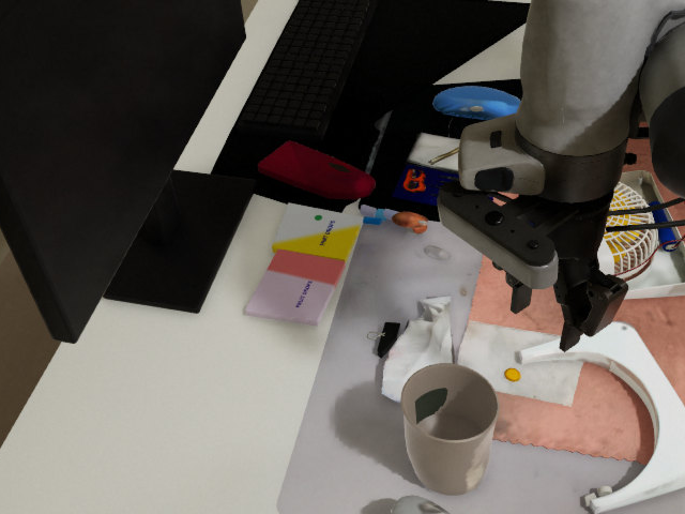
> i need the depth for the cup @ <454, 418>
I need it in m.
0.94 m
> How far is the keyboard @ <325, 46> located from the surface at <348, 62> in m?
0.05 m
> In three-dimensional space, how far apart are the dark blue rectangular slab @ <407, 196> and the cup @ <454, 418> in m?
0.37 m
> So how far away from us is the keyboard @ <325, 46> in this picture in m?
1.43 m
> Is the camera closer to the monitor @ <85, 136> than to the surface at <343, 56>? (yes/no)
yes
> How far does the dark blue rectangular slab @ <407, 196> lie from the point of view of this shot in m?
1.21 m
